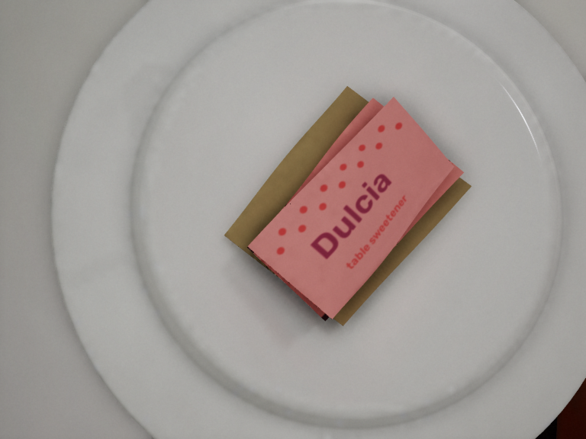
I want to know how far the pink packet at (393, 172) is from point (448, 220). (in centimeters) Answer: 3 centimetres
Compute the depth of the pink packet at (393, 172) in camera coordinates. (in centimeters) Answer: 31 centimetres
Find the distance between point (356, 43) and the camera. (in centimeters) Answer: 33 centimetres
